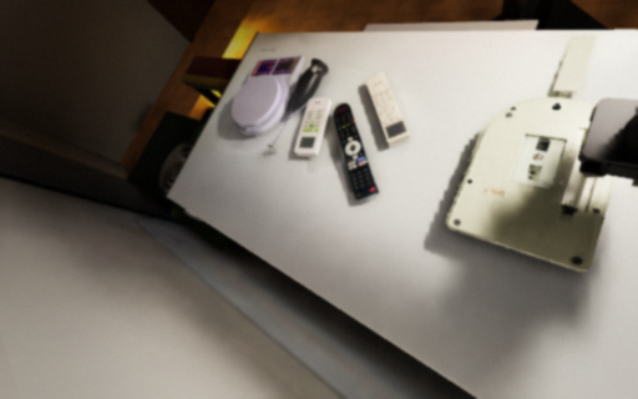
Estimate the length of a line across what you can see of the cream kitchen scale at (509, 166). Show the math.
Real size ~ 22.4 cm
Edges: (515, 250), (565, 98)
Apparent size = sqrt((565 - 515)**2 + (250 - 98)**2) = 160 px
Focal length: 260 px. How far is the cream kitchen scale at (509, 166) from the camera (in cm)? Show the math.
Depth = focal length * real size / apparent size = 260 * 22.4 / 160 = 36.4 cm
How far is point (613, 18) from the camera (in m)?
1.153
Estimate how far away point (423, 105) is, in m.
0.492
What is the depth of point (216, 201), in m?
0.653
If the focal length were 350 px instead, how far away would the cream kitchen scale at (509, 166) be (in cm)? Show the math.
Depth = focal length * real size / apparent size = 350 * 22.4 / 160 = 49.0 cm
